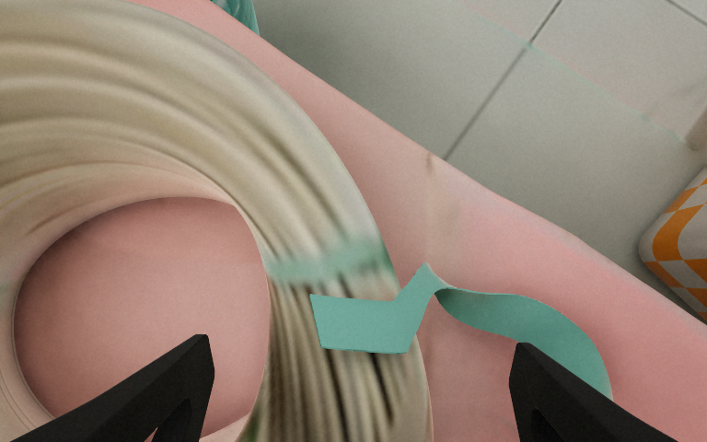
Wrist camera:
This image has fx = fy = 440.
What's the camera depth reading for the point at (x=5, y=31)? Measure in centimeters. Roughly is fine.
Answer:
10
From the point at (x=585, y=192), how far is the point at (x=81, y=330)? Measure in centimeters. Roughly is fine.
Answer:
47
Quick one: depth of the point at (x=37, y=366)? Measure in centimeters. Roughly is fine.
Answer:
16
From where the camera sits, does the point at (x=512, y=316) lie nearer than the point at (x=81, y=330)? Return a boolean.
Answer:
True
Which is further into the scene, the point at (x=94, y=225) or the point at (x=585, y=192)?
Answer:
point at (x=585, y=192)
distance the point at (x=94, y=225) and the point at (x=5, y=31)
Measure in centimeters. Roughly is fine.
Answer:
8
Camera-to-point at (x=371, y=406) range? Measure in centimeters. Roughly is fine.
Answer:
9
